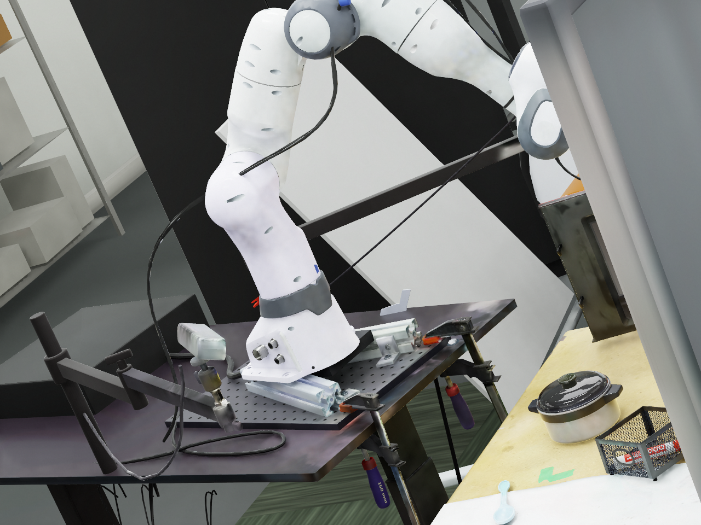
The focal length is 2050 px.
### Let me know the depth of the black mesh basket at (x=648, y=461).
(a) 299 cm
(b) 579 cm
(c) 2164 cm
(d) 1119 cm
(a)

### Checking: how far is the pot lid at (x=574, y=385) from my camera right now?
(a) 71 cm
(b) 152 cm
(c) 33 cm
(d) 325 cm
(d)

### So how far is the black mesh basket at (x=648, y=461) from the pot lid at (x=574, y=385)?
(a) 14 cm
(b) 29 cm
(b)

### closer to camera: pixel (x=239, y=79) or pixel (x=658, y=106)?
(a) pixel (x=239, y=79)
(b) pixel (x=658, y=106)
(b)

